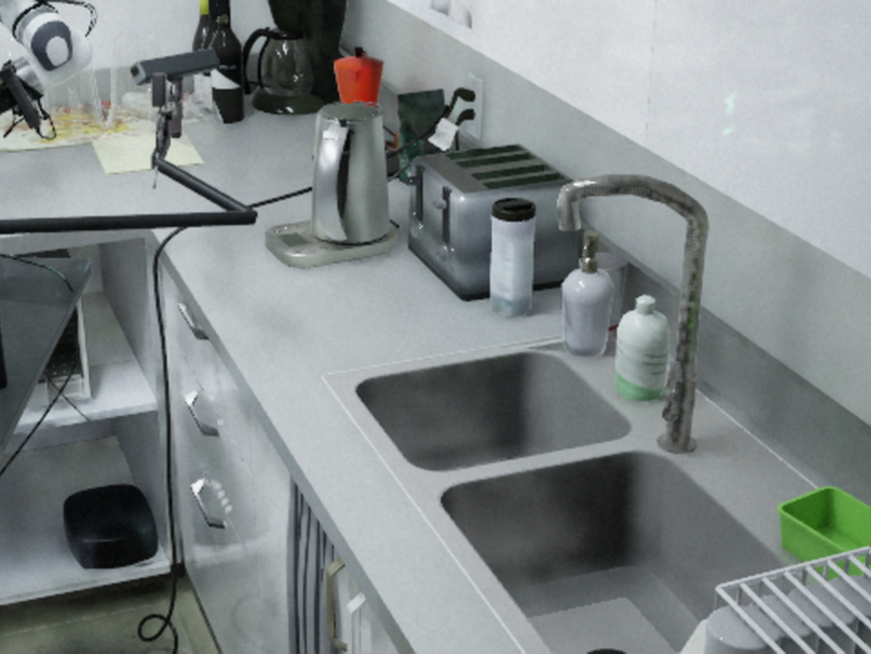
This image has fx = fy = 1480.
the black rounded appliance near (x=126, y=511) width, estimated (metres)	0.20
sensor-to-silver electric kettle near (x=338, y=168) distance (metres)	2.54
real length of the silver electric kettle near (x=338, y=168) (metres)	0.25
the drawer near (x=236, y=625) depth from viewpoint (metres)	2.76
